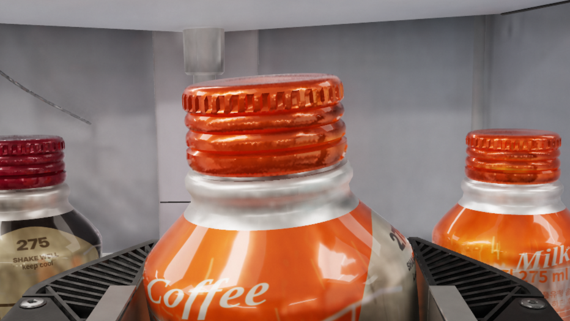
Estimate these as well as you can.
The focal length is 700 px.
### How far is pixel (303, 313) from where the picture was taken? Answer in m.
0.141 meters

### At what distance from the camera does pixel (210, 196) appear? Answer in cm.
15.3 centimeters

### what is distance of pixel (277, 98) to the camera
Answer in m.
0.147 meters

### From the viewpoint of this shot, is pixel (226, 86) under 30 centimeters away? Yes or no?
yes

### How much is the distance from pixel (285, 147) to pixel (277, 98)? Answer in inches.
0.4 inches

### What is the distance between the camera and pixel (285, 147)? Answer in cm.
14.8 centimeters

